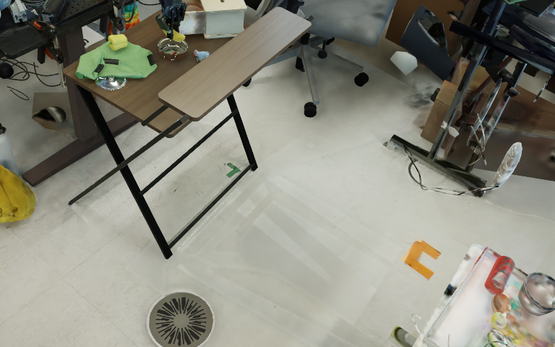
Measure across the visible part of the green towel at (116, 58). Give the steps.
Real size ≈ 23.6 cm
Endpoints: (79, 60), (153, 58)
Size in pixels = sqrt((153 - 79)^2 + (60 - 58)^2) = 74 px
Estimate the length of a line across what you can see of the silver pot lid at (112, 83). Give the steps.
Real size ≈ 9.3 cm
Endpoints: (96, 83), (126, 83)
Size in pixels = 126 - 96 = 30 px
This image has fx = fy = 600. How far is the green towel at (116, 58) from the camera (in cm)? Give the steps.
Depth = focal length * real size / size in pixels = 600 * 23.6 / 74 = 191.4 cm
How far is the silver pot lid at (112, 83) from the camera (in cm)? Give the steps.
Depth = focal length * real size / size in pixels = 600 * 9.3 / 30 = 186.0 cm
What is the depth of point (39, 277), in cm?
220.8
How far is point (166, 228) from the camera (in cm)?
242.2
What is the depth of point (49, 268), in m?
2.238
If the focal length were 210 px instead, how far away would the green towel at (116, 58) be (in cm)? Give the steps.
Depth = focal length * real size / size in pixels = 210 * 23.6 / 74 = 67.0 cm
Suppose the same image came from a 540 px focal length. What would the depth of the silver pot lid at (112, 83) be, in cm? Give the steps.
Depth = focal length * real size / size in pixels = 540 * 9.3 / 30 = 167.4 cm
